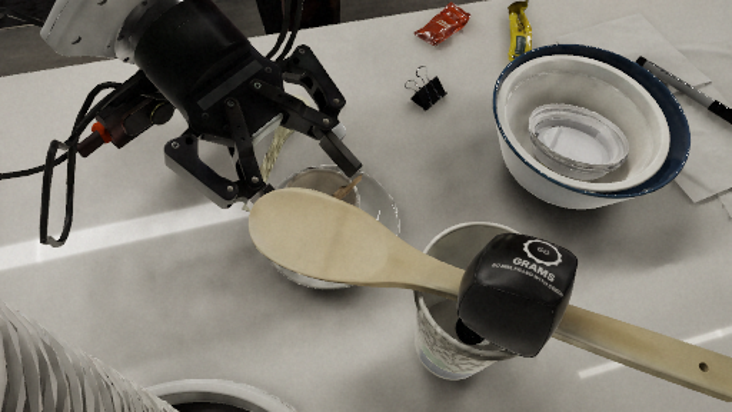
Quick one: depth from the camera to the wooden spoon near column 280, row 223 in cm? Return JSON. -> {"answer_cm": 34.1}
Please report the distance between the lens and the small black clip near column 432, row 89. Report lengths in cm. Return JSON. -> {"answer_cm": 56.5}
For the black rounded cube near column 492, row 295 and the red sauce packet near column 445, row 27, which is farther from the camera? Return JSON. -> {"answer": "red sauce packet"}
